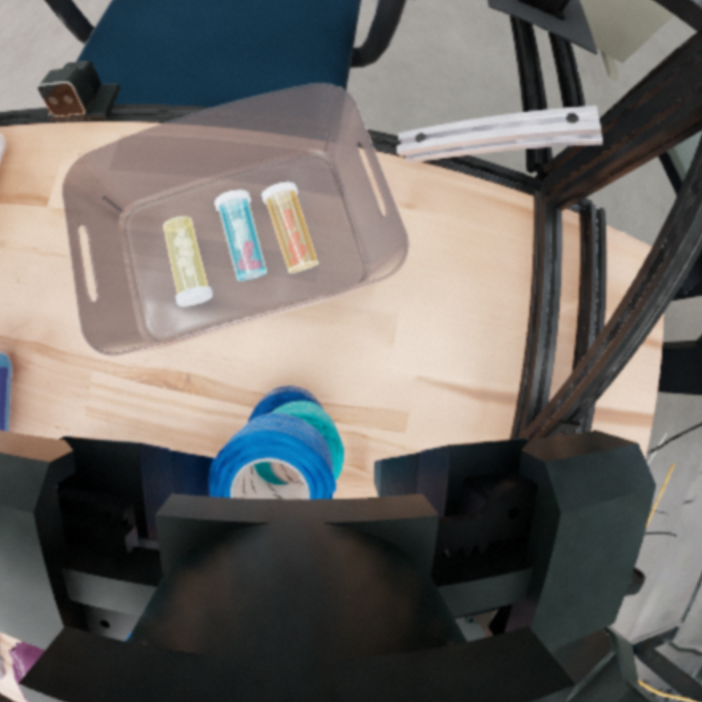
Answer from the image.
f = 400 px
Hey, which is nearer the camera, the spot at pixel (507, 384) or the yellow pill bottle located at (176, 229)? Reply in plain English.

The yellow pill bottle located at (176, 229), by the look of it.

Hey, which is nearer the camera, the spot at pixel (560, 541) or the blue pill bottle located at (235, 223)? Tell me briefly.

The spot at pixel (560, 541), by the look of it.

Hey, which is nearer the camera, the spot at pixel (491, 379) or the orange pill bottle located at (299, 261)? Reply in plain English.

The orange pill bottle located at (299, 261), by the look of it.

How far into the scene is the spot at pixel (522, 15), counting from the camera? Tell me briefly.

Estimated at 0.300 meters.

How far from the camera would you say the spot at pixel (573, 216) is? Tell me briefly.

Close to 0.325 meters.

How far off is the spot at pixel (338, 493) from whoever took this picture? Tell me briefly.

0.292 meters, roughly.

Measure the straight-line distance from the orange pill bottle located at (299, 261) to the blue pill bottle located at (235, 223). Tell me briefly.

~0.053 meters

